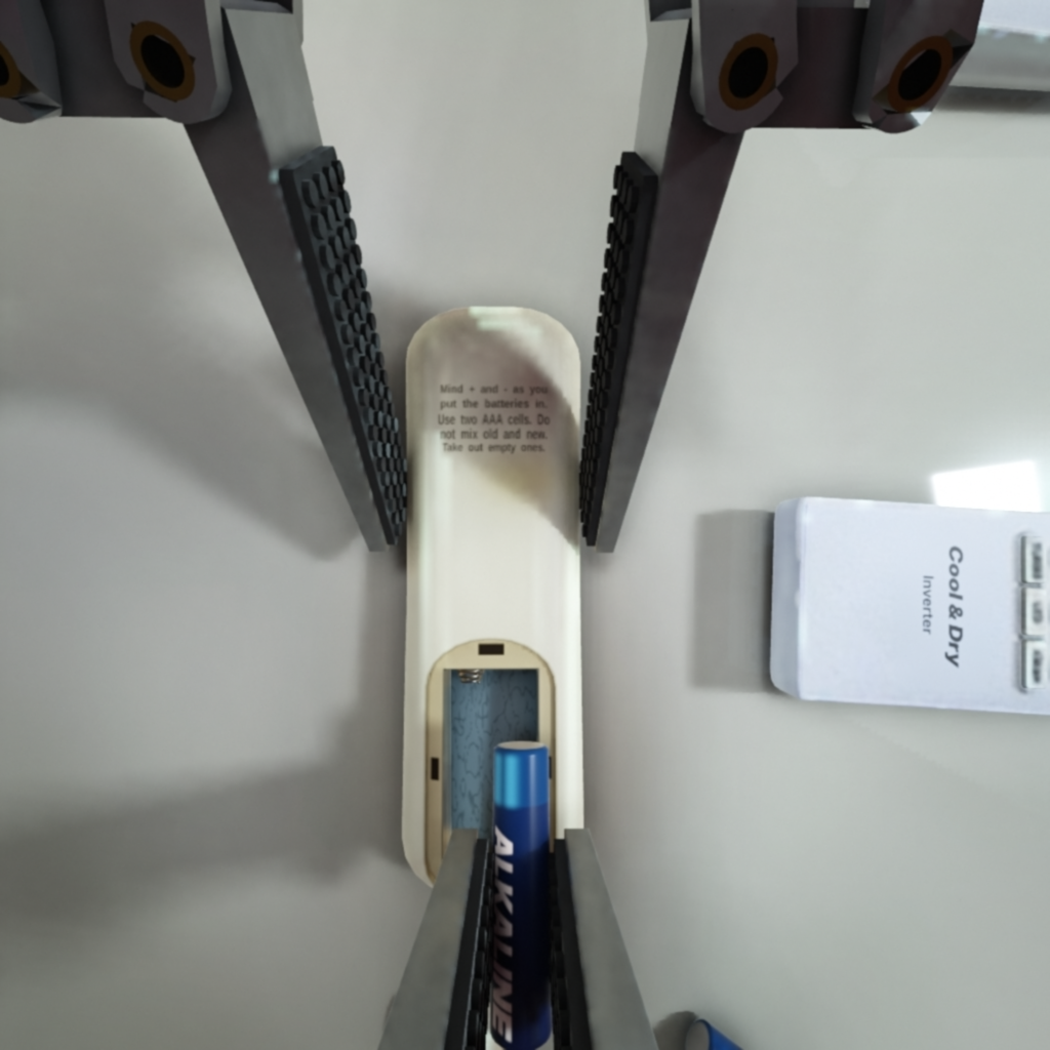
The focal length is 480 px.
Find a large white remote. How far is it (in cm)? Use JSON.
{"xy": [855, 586], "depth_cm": 11.3}
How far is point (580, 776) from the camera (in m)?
0.12
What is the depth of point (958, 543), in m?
0.11
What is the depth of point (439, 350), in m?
0.12
